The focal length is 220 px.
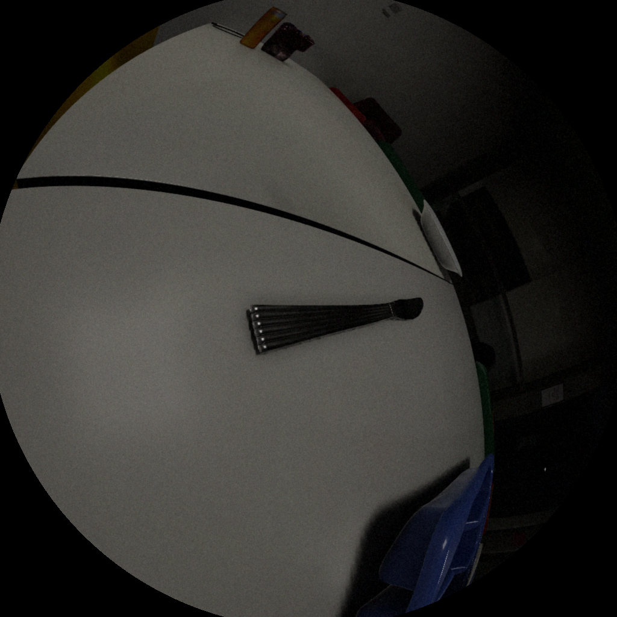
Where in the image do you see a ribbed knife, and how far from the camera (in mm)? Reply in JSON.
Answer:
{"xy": [269, 328], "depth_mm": 75}

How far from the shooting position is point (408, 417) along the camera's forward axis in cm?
13.2

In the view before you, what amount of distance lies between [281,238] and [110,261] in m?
0.075

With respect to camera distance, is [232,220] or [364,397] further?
[364,397]

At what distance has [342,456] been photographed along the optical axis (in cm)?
8.3

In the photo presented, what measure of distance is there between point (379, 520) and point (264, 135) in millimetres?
265

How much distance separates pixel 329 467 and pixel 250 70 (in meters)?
0.440

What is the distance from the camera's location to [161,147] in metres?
0.066

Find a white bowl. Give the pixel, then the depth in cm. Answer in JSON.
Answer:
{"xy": [429, 228], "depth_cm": 41.7}

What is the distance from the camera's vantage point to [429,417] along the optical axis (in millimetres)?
158

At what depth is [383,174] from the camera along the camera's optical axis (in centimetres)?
38.6

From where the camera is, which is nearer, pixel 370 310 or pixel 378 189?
pixel 370 310

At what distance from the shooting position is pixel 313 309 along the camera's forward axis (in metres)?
0.094

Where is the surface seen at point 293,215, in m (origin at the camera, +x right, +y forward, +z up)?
(-0.008, 0.115, 0.052)

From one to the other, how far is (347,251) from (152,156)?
12.7cm

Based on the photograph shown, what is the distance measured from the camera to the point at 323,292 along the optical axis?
11.0cm

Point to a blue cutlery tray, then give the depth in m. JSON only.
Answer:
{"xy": [417, 532], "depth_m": 0.073}

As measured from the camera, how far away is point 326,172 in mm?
171

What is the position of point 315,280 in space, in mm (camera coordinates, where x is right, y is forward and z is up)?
(3, 109, 14)

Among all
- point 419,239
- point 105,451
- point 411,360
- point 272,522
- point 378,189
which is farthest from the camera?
point 419,239
